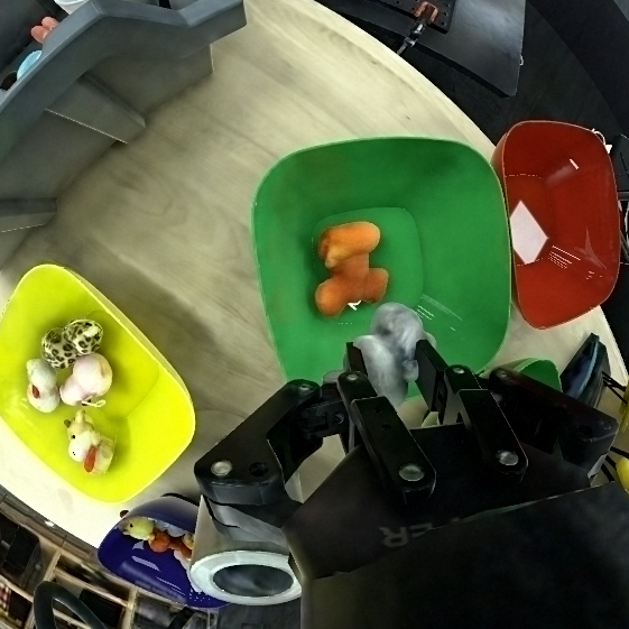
the orange-brown plush animal at pixel [353, 284] distance to camera:
26.2 centimeters
lens-to-red bowl at pixel [552, 227] distance:
30.6 centimeters
camera range gap pixel [468, 82] over the plush leopard at pixel [58, 348]:
81.3 centimeters
distance from camera to the pale pink plush animal at pixel [98, 379]:
24.3 centimeters
pixel [232, 552] compared to pixel [159, 421], nearer:
pixel [232, 552]
